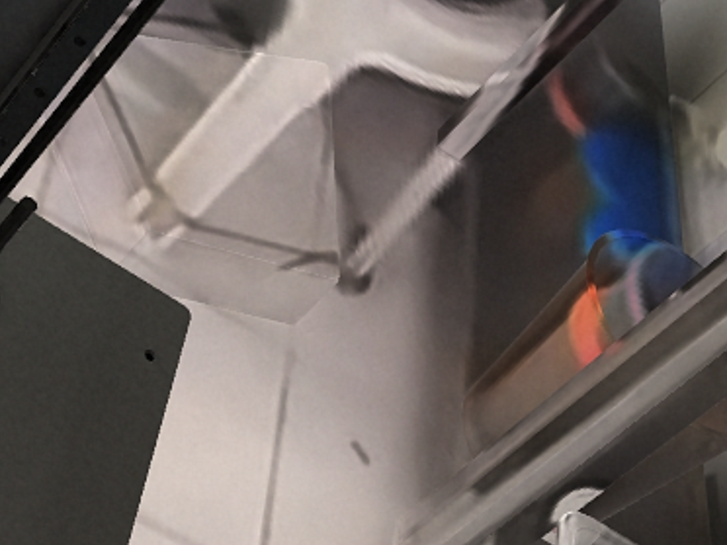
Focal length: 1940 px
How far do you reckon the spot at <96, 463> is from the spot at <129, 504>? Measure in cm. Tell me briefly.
Straight line: 3.2 cm.
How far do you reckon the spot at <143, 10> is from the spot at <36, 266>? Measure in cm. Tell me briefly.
Straight line: 24.7 cm.
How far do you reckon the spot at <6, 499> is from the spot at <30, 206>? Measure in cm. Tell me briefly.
Straight line: 18.1 cm.
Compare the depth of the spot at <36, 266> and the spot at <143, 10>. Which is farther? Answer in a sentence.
It would be the spot at <36, 266>.
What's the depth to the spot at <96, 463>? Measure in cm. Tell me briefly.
Roughly 114.8 cm.
